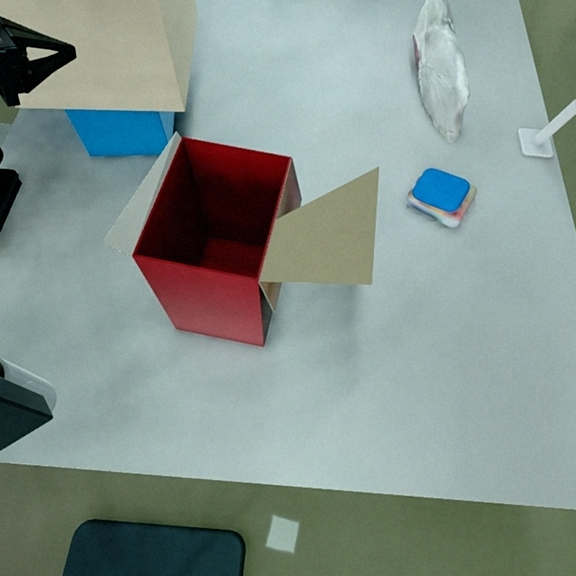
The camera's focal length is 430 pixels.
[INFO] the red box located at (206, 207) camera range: 76.0 cm
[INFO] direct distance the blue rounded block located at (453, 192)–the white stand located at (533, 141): 29.2 cm
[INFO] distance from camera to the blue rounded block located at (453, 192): 84.7 cm
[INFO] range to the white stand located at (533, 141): 96.5 cm
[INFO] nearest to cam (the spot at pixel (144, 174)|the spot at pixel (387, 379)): the spot at pixel (387, 379)
